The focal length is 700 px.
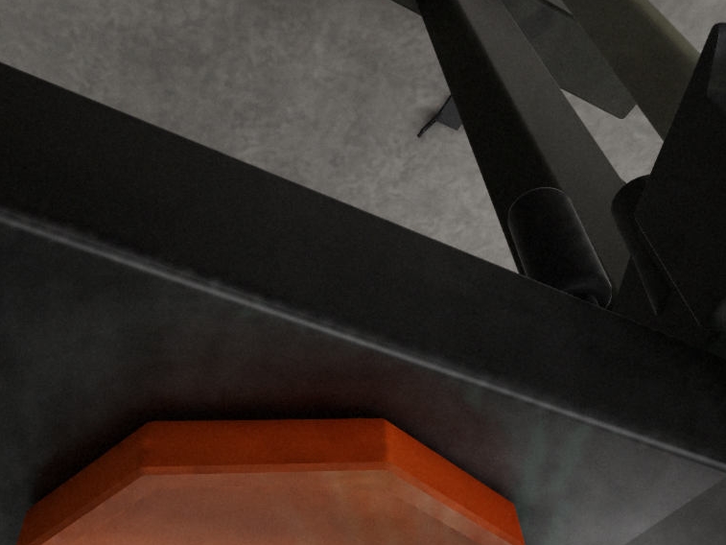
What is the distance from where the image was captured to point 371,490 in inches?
3.07

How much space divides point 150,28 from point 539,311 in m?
0.864

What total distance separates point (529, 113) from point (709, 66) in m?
0.364

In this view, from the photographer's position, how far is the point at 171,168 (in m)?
0.075

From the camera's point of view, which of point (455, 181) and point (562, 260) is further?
point (455, 181)

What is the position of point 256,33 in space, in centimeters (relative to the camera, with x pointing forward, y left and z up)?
(86.9, 13.4, 29.5)

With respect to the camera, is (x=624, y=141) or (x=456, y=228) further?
(x=456, y=228)

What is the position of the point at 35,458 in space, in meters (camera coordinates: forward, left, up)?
(0.081, 0.040, -0.023)

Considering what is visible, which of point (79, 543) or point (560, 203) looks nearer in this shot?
point (79, 543)

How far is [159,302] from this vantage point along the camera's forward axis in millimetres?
67

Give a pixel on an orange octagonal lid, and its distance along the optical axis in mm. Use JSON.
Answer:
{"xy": [338, 509], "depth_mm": 80}

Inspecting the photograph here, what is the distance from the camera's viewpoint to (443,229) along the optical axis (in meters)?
1.090

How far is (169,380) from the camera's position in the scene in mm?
74

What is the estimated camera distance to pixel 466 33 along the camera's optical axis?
0.597 metres

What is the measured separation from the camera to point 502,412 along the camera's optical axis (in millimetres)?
82

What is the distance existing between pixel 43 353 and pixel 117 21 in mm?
875

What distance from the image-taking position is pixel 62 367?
0.234 ft

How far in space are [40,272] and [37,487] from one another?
0.123 feet
